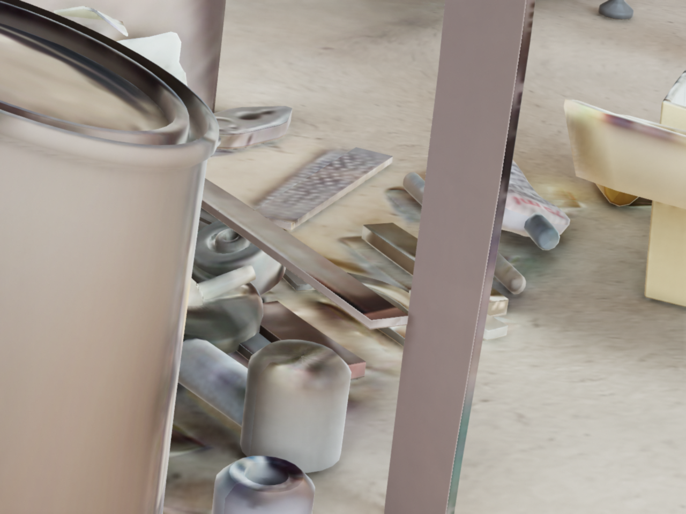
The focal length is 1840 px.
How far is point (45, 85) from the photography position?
643 millimetres

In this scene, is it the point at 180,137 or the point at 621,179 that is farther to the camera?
the point at 621,179

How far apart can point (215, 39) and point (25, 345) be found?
0.631m

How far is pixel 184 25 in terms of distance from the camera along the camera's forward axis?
1191 millimetres

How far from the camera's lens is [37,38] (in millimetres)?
698

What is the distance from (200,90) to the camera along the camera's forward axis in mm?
1214

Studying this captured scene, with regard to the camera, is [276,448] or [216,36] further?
[216,36]

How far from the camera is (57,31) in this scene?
70.1 cm

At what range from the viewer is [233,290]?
920 millimetres

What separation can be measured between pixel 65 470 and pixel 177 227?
0.297 feet

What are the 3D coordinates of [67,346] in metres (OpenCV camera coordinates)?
(-0.091, 0.030, 0.604)

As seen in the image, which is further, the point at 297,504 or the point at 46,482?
the point at 297,504

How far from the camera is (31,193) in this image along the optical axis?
22.83 inches

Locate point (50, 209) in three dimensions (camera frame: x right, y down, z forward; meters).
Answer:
(-0.093, -0.015, 0.584)

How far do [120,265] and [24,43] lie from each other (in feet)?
0.404

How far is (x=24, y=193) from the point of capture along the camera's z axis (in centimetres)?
57.9

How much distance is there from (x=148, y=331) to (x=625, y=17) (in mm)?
1066
